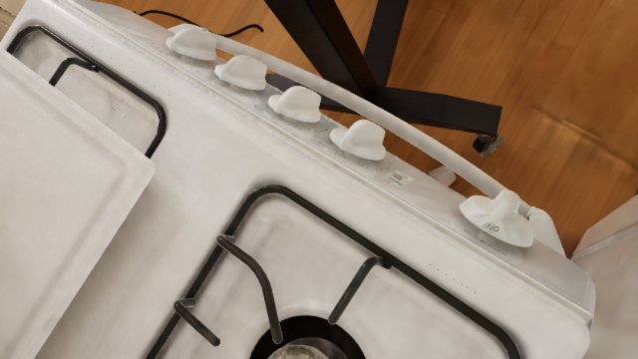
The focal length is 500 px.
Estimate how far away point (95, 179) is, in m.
0.39
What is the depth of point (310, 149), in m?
0.41
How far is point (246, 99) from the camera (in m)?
0.46
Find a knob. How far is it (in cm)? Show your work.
Position in the image: (507, 220)
Edges: (470, 197), (533, 228)
Size in the image = sqrt((533 - 470)^2 + (228 - 197)^2) = 70 px
True size ≈ 5.0 cm
Distance = focal length * true size / size in the image = 500 * 5.0 / 70 = 35.7 cm
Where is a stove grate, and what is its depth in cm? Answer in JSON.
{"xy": [474, 315], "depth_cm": 32.0}
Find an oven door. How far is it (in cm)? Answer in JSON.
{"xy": [446, 159], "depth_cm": 51.6}
